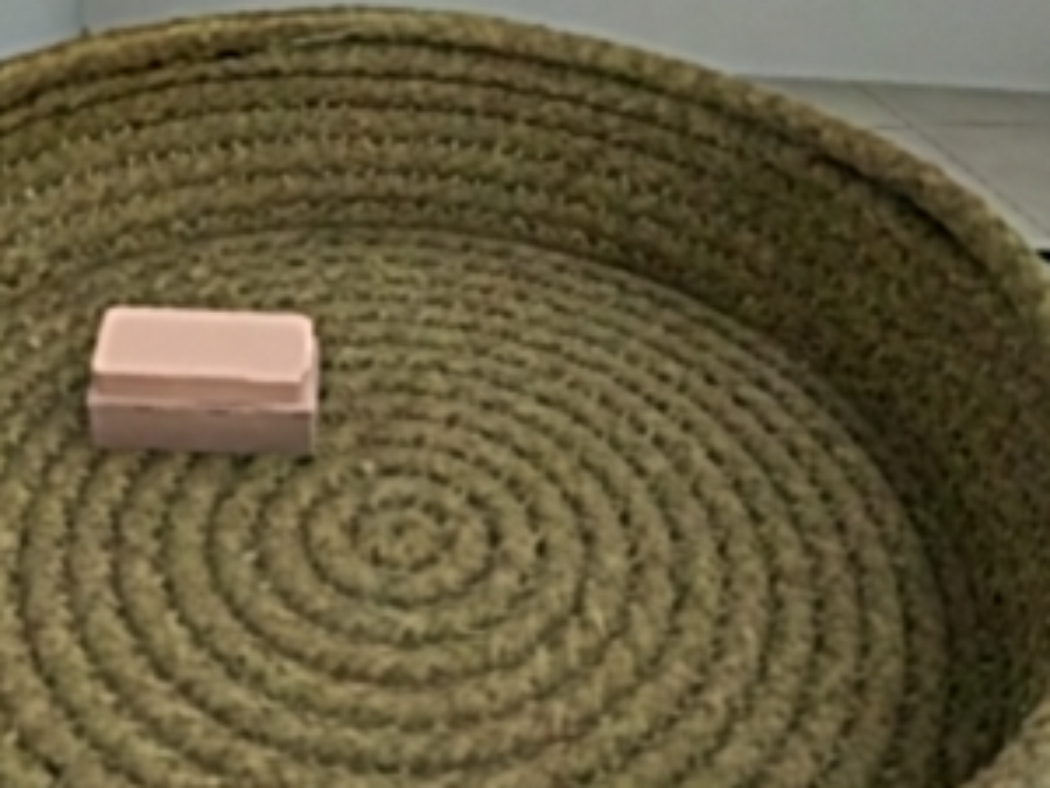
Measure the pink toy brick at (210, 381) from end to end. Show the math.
True size ≈ 3.7 cm
Edge pixels: (91, 376), (318, 386)
Size in pixels = √((318 - 91)² + (386 - 376)²) = 227 px
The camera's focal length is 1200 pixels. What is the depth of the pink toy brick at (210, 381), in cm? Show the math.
Distance = focal length × true size / size in pixels = 1200 × 3.7 / 227 = 19.6 cm
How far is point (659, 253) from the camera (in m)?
0.26
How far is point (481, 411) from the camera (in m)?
0.21
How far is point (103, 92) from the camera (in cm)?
21.8
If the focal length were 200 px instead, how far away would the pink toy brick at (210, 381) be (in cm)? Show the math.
Distance = focal length × true size / size in pixels = 200 × 3.7 / 227 = 3.3 cm
